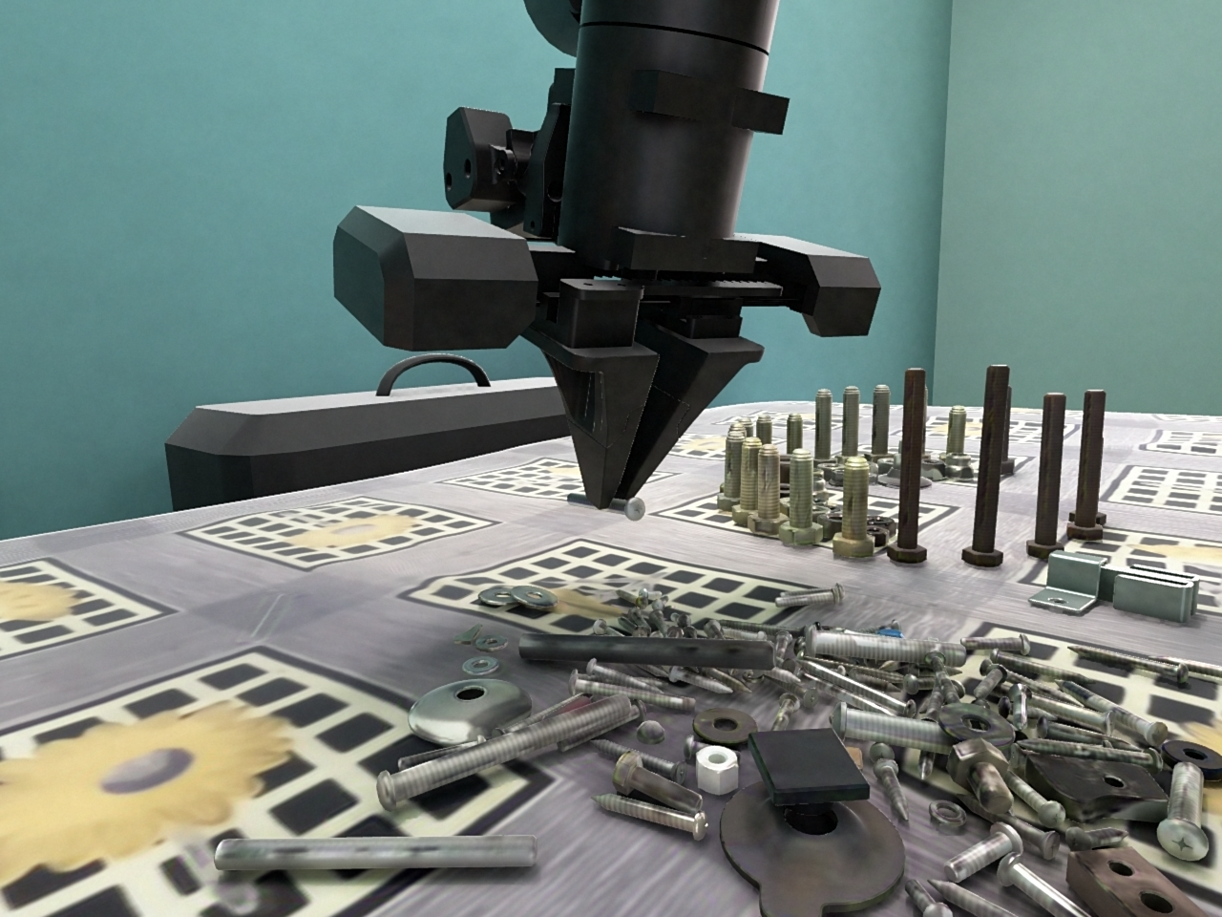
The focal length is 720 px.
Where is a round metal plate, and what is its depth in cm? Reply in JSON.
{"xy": [762, 837], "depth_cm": 13.9}
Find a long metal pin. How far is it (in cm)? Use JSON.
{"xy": [229, 850], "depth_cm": 13.7}
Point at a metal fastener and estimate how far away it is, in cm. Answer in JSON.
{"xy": [1076, 714], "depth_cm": 18.1}
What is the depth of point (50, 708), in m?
0.202
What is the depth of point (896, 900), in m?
0.129
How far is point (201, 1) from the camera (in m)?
0.722
